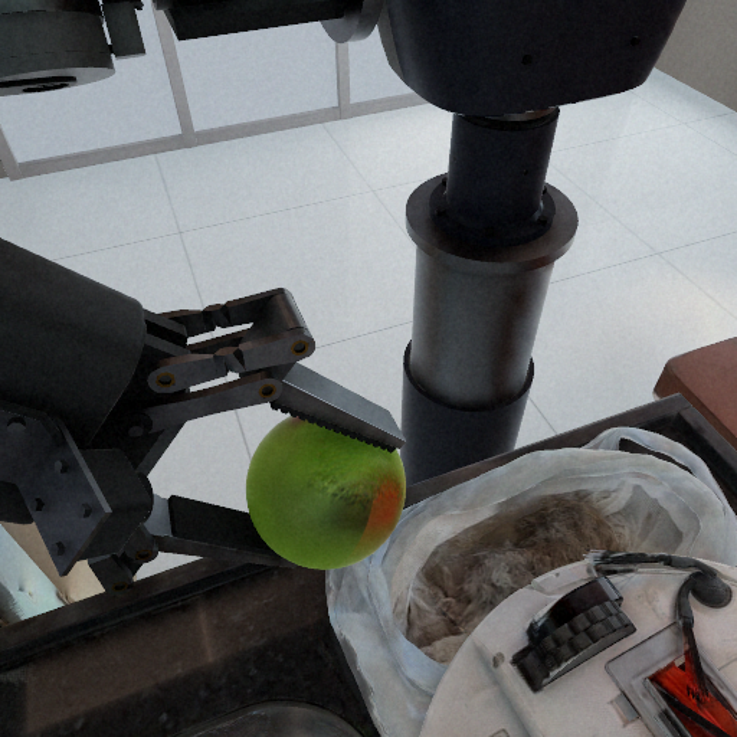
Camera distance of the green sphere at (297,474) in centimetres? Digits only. 23.9
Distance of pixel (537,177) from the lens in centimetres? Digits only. 60.4
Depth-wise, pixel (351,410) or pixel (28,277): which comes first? pixel (28,277)
